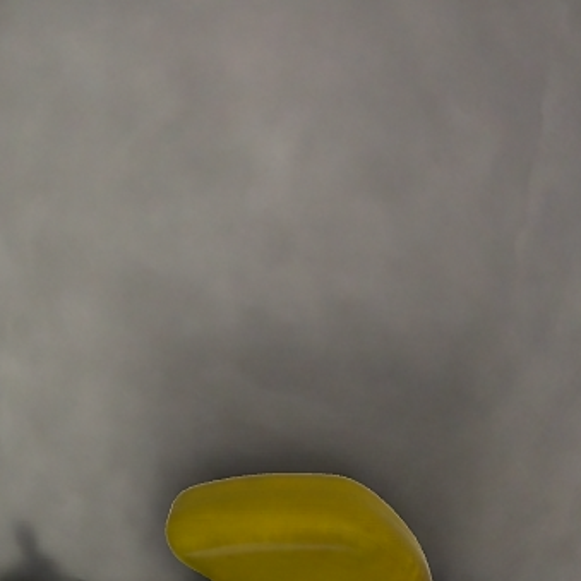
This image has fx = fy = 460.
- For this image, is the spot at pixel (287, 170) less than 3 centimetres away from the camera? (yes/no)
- no
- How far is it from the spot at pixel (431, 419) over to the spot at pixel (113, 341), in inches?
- 2.3 inches
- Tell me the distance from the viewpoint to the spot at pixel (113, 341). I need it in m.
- 0.075 metres
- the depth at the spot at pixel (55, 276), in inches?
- 2.9 inches
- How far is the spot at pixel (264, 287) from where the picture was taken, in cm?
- 7.2 centimetres
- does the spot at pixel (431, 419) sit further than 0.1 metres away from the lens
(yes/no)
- no
